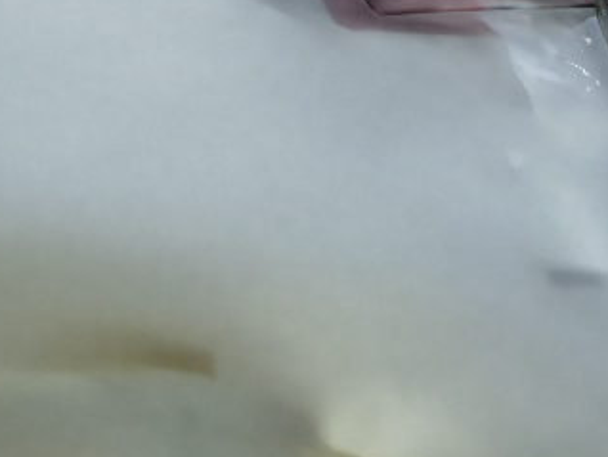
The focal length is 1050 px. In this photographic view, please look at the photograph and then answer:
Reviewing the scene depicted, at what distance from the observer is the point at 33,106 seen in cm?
32.3

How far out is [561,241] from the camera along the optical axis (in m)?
0.37

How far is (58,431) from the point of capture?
25.0 cm

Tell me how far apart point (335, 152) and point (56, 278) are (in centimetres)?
11.8

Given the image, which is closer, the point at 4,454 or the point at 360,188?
the point at 4,454

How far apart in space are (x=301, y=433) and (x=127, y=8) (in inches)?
6.95

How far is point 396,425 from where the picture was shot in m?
0.29

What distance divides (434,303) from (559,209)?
8.0cm

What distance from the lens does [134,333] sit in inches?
10.94

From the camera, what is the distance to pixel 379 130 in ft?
1.24

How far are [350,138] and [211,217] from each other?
73 millimetres

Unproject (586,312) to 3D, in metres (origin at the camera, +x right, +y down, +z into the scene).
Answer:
(0.089, 0.026, 0.350)

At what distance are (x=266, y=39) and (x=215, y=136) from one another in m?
0.07

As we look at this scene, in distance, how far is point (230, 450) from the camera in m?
0.27

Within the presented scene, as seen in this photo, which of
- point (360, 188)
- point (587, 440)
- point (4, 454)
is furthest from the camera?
point (360, 188)

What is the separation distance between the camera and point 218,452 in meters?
0.26

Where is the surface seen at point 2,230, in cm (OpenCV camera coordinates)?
(-8.3, 0.1, 28.5)

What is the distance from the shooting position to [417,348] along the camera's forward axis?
0.31 m

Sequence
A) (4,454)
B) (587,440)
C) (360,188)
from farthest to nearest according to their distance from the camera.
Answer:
(360,188), (587,440), (4,454)

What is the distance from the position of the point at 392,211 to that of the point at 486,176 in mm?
49

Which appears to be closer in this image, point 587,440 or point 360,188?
point 587,440

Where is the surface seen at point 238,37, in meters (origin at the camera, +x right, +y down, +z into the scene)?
(-0.024, -0.071, 0.387)
